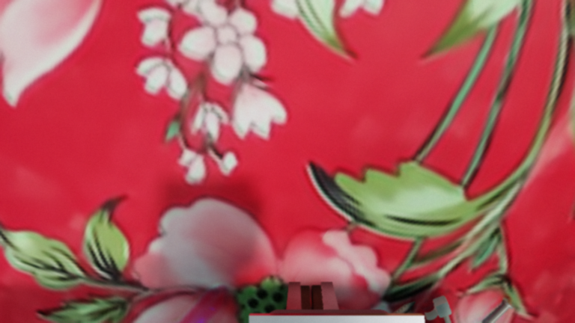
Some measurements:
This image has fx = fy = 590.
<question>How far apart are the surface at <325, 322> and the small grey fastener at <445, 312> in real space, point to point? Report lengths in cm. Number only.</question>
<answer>11.4</answer>
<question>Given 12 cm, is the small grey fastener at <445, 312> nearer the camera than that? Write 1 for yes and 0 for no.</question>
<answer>0</answer>
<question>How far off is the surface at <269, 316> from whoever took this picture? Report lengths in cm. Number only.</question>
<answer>9.1</answer>
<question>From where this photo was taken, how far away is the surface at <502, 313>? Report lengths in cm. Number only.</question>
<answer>19.5</answer>
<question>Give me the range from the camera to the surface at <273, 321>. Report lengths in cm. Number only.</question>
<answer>9.1</answer>
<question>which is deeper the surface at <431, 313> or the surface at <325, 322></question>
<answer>surface at <431, 313></answer>
